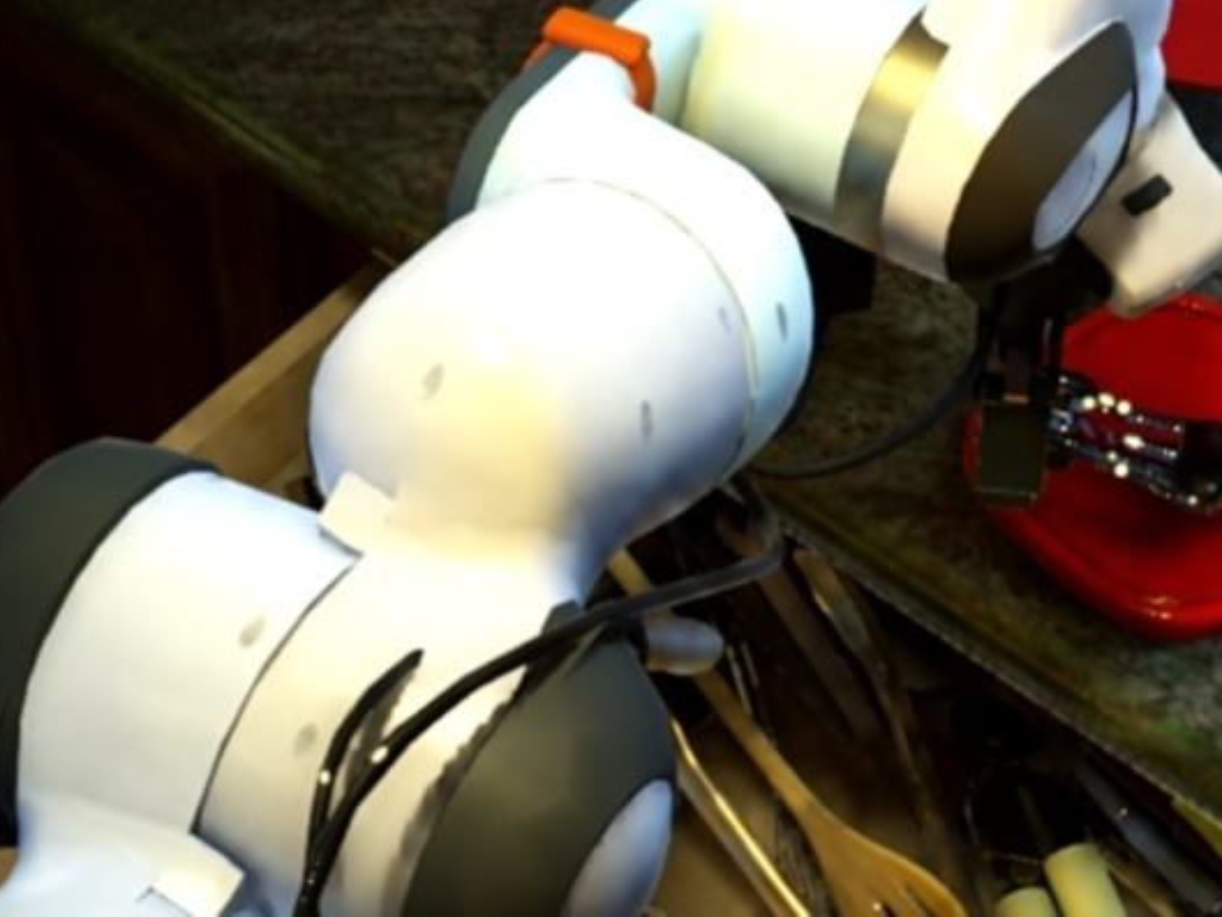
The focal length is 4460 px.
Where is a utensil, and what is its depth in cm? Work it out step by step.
Location: (994, 728)
Endpoints: (972, 836), (1062, 796)
Apparent size = sqrt((1062 - 972)**2 + (836 - 796)**2) = 98 px
True size ~ 4.7 cm
Depth = focal length * true size / apparent size = 4460 * 4.7 / 98 = 213.9 cm
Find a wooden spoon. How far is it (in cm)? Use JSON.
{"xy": [858, 895], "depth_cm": 195.1}
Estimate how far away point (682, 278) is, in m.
1.31
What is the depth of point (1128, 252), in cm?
165.6
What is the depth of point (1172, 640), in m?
1.89
